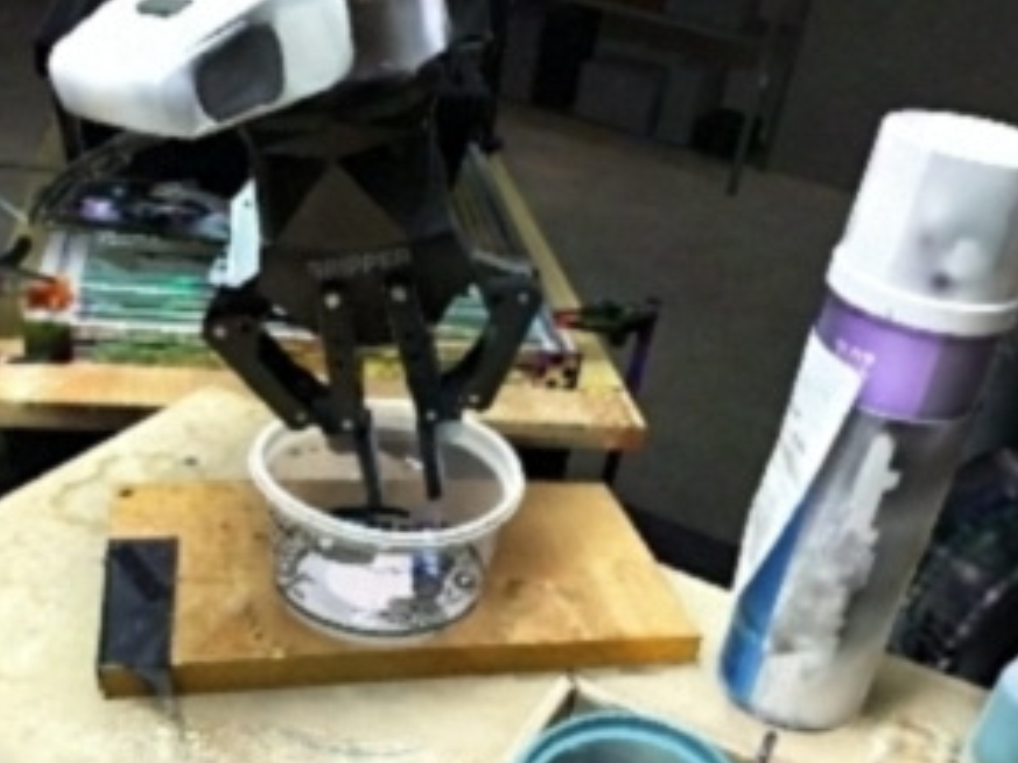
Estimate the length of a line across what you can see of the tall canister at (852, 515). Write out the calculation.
Actual span: about 6.8 cm
Edge pixels: (763, 485), (926, 540)
Span in the image = sqrt((926 - 763)^2 + (540 - 485)^2) = 172 px
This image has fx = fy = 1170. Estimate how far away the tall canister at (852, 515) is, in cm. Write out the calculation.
Depth = focal length * actual span / span in the image = 1170 * 6.8 / 172 = 46.3 cm
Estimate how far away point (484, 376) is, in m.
0.466
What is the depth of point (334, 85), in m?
0.367
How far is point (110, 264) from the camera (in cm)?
113.6
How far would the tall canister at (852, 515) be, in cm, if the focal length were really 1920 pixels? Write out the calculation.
Depth = focal length * actual span / span in the image = 1920 * 6.8 / 172 = 75.9 cm
